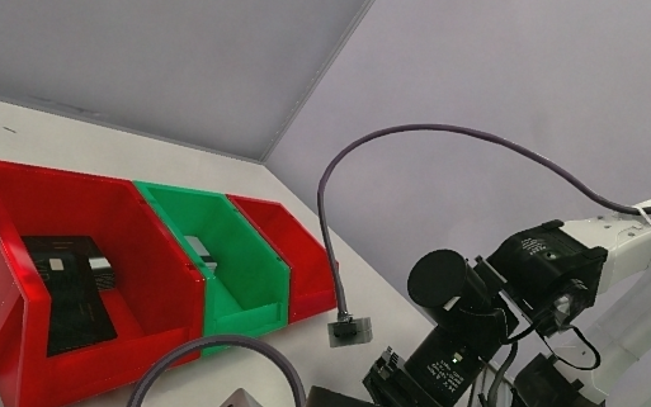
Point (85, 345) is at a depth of 29cm.
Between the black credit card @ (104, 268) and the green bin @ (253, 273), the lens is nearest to the black credit card.
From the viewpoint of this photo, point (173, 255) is 32cm away.
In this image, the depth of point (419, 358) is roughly 33cm.
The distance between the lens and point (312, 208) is 101cm.
